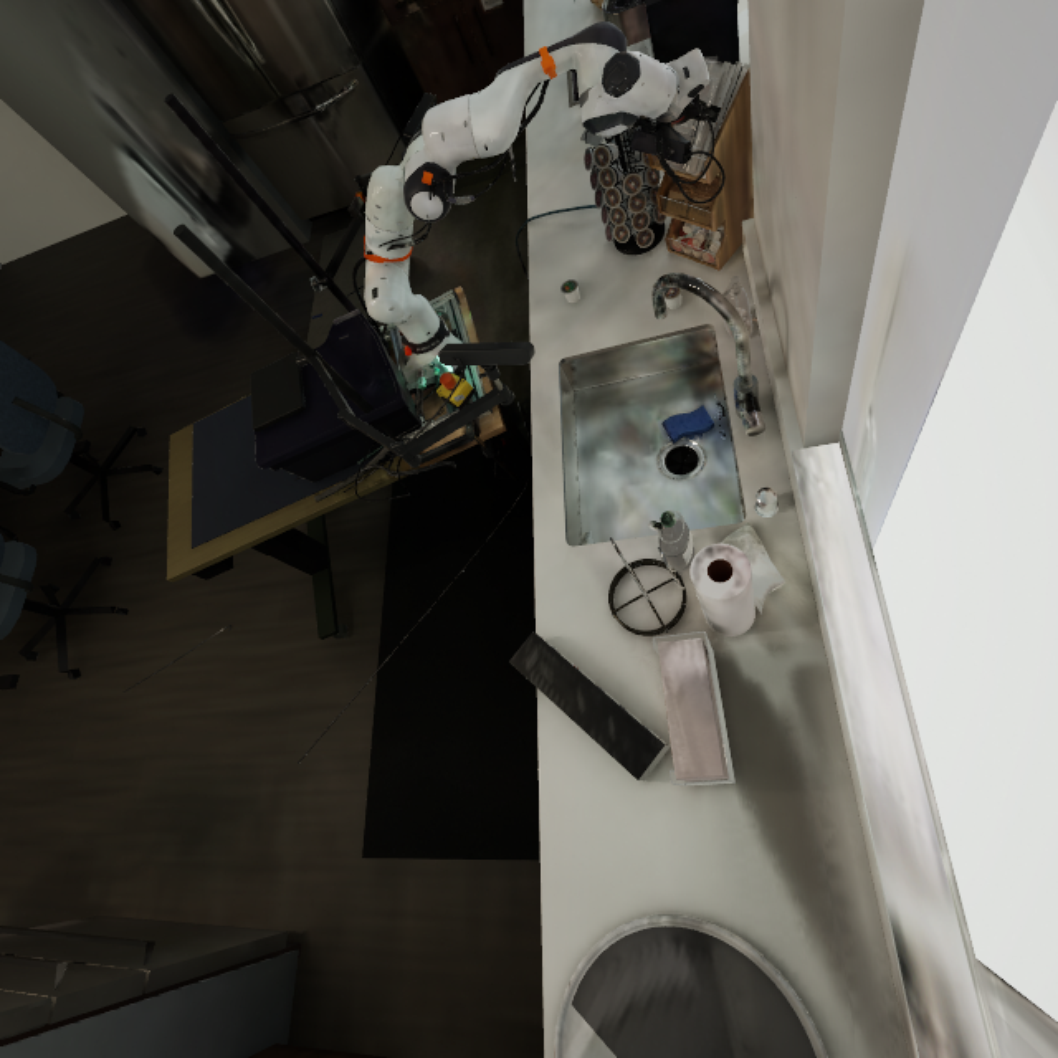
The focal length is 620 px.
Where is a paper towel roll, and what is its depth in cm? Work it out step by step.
Pixel: (711, 569)
Opposite edges: (695, 592), (751, 587)
Apparent size = sqrt((751 - 695)^2 + (592 - 587)^2) = 56 px
Physical size: about 9.2 cm
Distance = focal length * physical size / apparent size = 620 * 9.2 / 56 = 101.9 cm
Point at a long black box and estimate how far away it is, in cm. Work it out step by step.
Pixel: (647, 751)
Opposite edges: (519, 648), (656, 765)
Apparent size = sqrt((656 - 519)^2 + (765 - 648)^2) = 180 px
Physical size: about 36.3 cm
Distance = focal length * physical size / apparent size = 620 * 36.3 / 180 = 125.0 cm
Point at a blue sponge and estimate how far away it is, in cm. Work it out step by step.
Pixel: (696, 422)
Opposite edges: (666, 432), (709, 416)
Apparent size = sqrt((709 - 666)^2 + (432 - 416)^2) = 46 px
Physical size: about 11.6 cm
Distance = focal length * physical size / apparent size = 620 * 11.6 / 46 = 156.3 cm
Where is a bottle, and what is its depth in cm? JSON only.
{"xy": [675, 534], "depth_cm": 120.5}
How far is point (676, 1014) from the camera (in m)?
1.06
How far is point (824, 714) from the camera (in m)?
1.17
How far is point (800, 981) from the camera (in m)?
1.04
